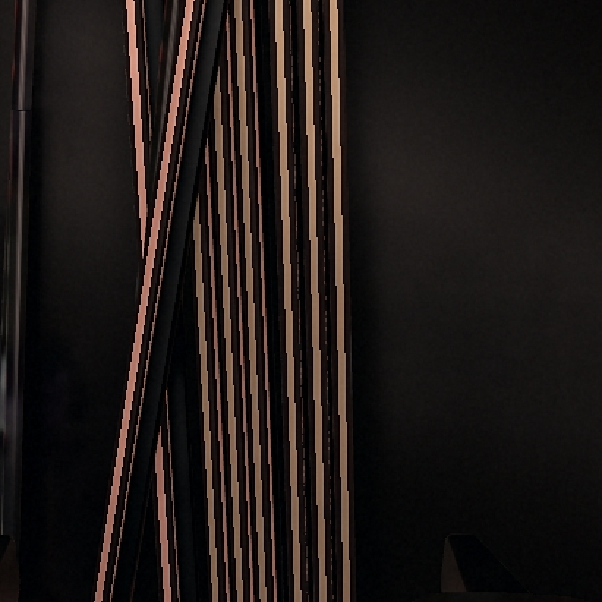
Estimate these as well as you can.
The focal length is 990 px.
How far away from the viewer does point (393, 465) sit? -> The estimated depth of point (393, 465) from the camera is 19.1 centimeters.
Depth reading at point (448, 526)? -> The estimated depth of point (448, 526) from the camera is 19.2 centimeters.
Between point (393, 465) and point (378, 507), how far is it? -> The direct distance between point (378, 507) and point (393, 465) works out to 0.9 centimeters.
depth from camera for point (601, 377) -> The distance between the lens and point (601, 377) is 18.6 centimeters.
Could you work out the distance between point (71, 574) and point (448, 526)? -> Going straight from point (71, 574) to point (448, 526) covers 7.4 centimeters.
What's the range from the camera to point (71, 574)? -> Seen from the camera, point (71, 574) lies at a depth of 19.4 centimeters.
